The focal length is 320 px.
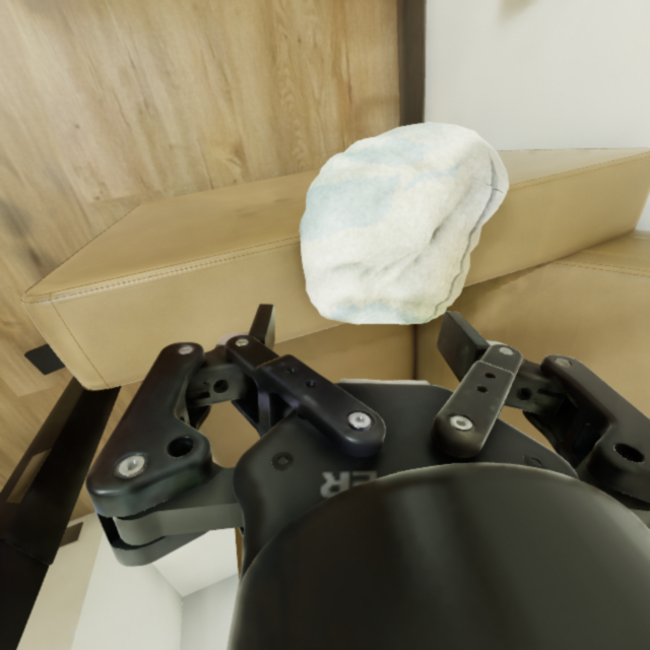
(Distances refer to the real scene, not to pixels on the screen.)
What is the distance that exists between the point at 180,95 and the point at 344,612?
0.989 metres

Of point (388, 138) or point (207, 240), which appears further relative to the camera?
point (207, 240)

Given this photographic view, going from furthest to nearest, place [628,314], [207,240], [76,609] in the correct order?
[76,609], [628,314], [207,240]

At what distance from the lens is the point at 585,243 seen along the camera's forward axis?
0.403 m

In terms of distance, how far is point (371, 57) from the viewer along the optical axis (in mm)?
846

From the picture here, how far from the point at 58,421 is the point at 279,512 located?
688 mm

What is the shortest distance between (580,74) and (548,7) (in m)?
0.123

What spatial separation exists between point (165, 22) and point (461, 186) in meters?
0.851

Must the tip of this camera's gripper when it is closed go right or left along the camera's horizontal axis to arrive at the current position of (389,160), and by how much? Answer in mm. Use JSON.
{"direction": "right", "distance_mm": 31}

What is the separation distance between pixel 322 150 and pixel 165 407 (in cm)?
97.9

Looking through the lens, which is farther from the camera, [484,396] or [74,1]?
[74,1]

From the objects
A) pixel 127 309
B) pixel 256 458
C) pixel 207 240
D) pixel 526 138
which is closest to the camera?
pixel 256 458

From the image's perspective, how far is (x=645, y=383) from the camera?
382 millimetres

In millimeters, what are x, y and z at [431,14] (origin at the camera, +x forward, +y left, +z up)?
(724, -241, 706)

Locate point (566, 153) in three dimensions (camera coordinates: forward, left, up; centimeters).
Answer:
(44.5, -33.7, 23.9)

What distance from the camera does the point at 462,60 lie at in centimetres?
67.8

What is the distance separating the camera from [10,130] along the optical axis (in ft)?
2.281

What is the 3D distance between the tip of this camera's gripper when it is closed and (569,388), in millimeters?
99

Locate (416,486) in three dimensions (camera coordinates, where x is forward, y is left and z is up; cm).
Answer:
(4.2, -1.2, -2.1)

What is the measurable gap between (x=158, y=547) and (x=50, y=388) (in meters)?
1.211

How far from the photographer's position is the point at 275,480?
6.9 centimetres

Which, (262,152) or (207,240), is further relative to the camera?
(262,152)

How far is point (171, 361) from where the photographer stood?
10.2 cm

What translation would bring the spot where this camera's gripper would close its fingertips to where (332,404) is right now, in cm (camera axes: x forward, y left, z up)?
(-9.4, 1.4, -2.7)

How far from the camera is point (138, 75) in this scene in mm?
720

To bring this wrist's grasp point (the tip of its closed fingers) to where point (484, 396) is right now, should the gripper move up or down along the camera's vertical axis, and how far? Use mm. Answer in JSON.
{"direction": "down", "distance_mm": 26}

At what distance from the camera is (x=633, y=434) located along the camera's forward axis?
84mm
